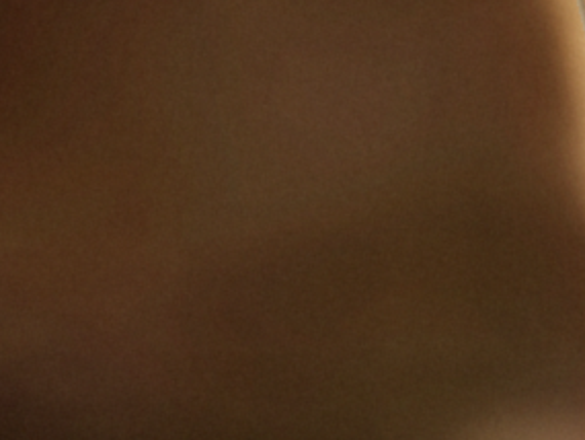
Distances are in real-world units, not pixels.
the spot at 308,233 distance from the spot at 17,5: 1 inch.
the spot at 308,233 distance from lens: 5 inches.
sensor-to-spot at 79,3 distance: 4 inches.
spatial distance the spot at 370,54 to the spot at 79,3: 1 inch.
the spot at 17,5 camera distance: 4 inches.
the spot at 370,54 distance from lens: 4 inches.
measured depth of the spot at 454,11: 4 inches.
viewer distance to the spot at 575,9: 4 inches.
